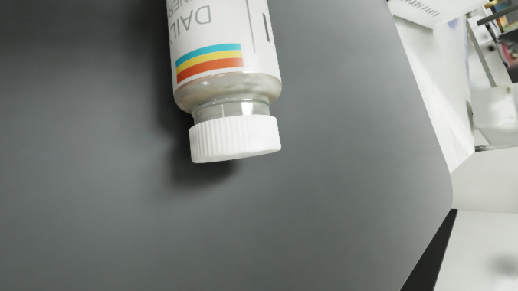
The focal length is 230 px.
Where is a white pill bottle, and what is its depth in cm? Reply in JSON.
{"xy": [234, 37], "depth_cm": 8.8}
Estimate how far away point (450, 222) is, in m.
1.360
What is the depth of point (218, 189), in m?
0.119
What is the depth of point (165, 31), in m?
0.125
